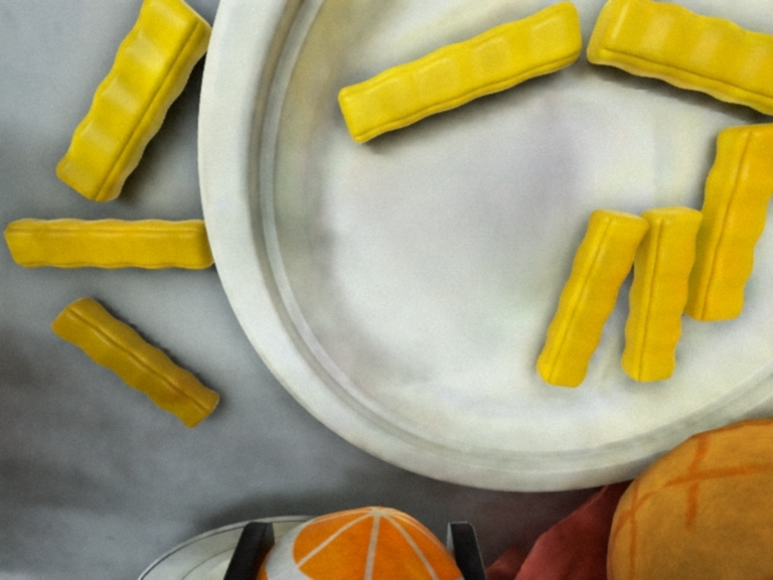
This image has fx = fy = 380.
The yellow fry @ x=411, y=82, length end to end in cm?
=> Approx. 5.2cm.
